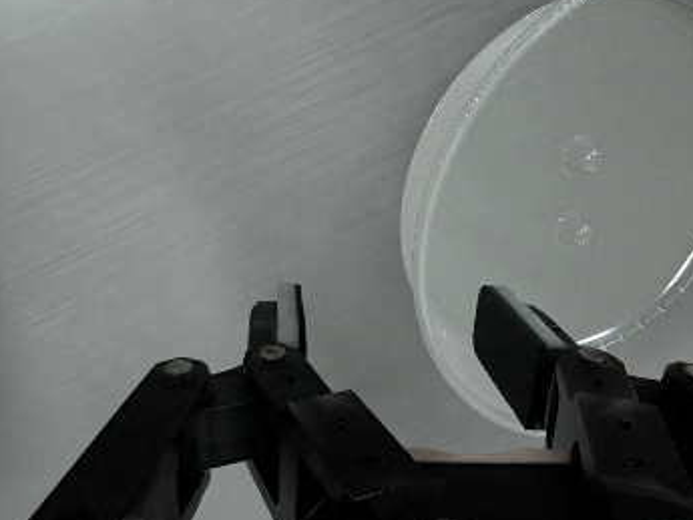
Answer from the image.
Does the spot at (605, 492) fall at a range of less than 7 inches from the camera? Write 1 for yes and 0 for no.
1

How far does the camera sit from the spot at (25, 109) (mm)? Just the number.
241

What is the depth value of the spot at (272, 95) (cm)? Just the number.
27.5

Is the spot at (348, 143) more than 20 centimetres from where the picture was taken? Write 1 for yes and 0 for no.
1

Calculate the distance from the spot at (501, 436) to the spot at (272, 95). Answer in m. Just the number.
0.287

